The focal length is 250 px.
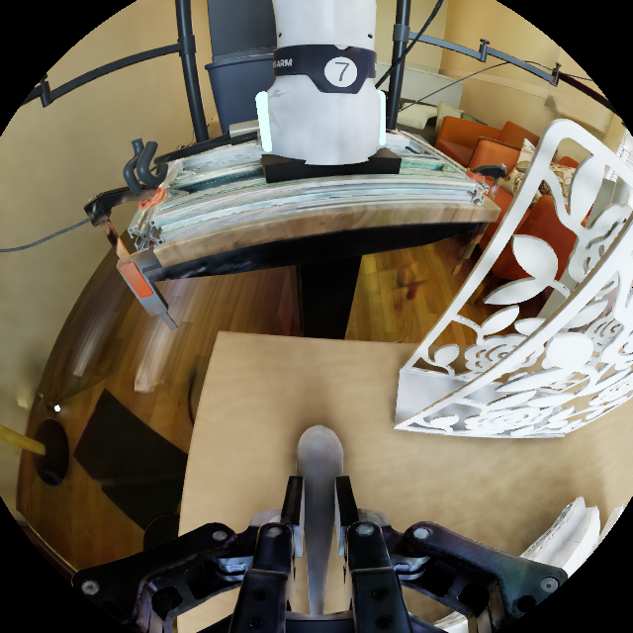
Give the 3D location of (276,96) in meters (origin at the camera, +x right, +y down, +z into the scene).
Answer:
(-0.044, -0.241, 0.197)

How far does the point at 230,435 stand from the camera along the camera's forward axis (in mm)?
130

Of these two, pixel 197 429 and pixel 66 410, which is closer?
pixel 197 429

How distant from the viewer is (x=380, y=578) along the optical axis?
36mm

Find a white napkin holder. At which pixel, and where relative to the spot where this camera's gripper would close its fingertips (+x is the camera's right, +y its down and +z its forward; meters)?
(507, 411), offset (0.080, -0.047, -0.024)

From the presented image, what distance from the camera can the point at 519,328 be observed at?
88 millimetres

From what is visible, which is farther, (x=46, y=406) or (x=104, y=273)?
(x=104, y=273)

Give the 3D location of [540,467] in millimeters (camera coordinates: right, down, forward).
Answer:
(162, 109, 105)

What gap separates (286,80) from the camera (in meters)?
0.18

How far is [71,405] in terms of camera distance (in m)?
0.76

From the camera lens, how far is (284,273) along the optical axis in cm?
122.1

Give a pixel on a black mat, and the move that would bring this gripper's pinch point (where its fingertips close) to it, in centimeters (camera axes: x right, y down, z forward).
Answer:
[144,458], offset (-65.8, 45.6, 58.9)

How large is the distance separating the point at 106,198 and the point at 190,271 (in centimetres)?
15.4

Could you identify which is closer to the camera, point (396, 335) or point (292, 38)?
point (292, 38)

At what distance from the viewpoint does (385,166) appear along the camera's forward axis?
0.877 ft

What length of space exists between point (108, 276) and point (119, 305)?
1.182 ft

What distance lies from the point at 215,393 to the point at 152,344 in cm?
108.6

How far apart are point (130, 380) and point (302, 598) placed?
115.4 centimetres

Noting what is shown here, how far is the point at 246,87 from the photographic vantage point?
15.37 inches
